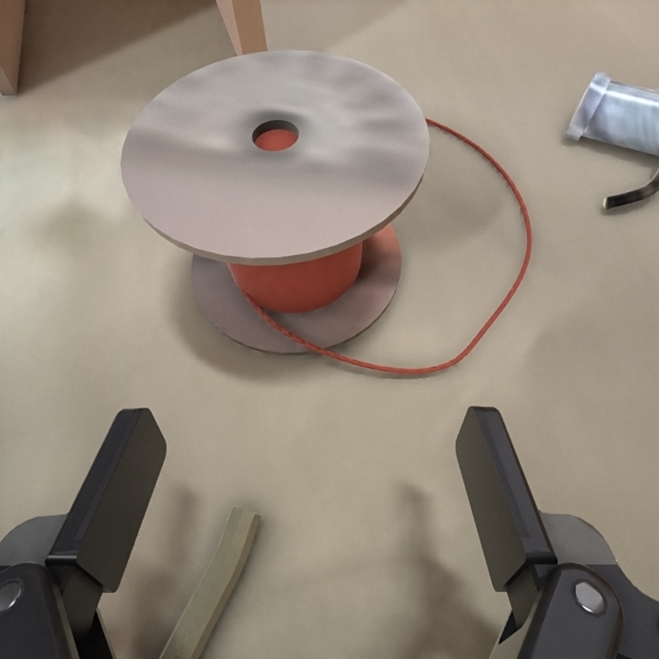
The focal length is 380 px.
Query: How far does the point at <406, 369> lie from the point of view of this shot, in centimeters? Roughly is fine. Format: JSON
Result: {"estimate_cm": 18}
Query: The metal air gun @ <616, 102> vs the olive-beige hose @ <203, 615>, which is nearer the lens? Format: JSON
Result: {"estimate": "olive-beige hose"}
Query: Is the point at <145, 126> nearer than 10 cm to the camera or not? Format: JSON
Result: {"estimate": false}
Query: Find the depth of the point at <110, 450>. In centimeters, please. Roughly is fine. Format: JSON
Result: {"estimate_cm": 9}
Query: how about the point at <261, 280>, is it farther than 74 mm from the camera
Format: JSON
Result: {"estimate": true}
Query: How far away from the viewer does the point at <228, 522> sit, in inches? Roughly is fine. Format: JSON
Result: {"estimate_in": 6}
